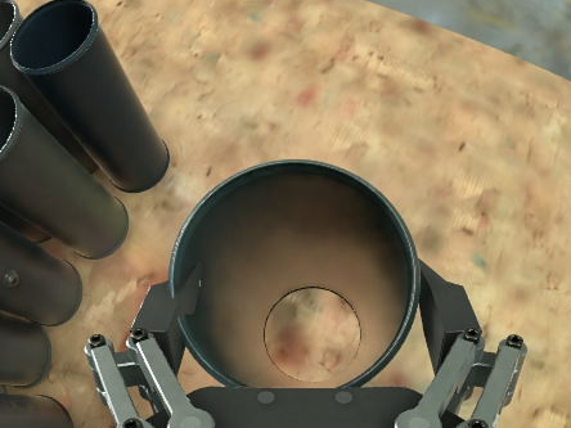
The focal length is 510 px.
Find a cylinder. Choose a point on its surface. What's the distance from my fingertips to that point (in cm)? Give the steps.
Where the fingertips would meet: pixel (306, 255), depth ≈ 21.4 cm
Cylinder: pixel (277, 216), depth ≈ 23.9 cm
Ahead = object depth − fingertip depth = 23.9 − 21.4 = 2.5 cm
Right of the fingertips ≈ -1.4 cm
Down from the fingertips ≈ -1.5 cm
Distance = √(ahead² + right² + down²) = √(2.5² + (-1.4)² + (-1.5)²) = 3.2 cm
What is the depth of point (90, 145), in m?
0.506
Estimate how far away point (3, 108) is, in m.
0.407
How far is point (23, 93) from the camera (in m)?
0.454
